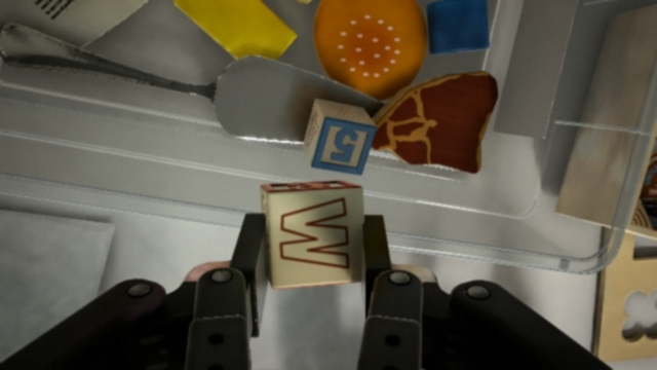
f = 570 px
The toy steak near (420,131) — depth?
Roughly 12.9 inches.
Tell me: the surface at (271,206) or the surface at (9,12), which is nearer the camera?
The surface at (271,206).
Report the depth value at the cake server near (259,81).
Roughly 12.2 inches.
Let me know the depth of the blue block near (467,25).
Roughly 12.4 inches.
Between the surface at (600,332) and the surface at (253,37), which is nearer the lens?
The surface at (253,37).
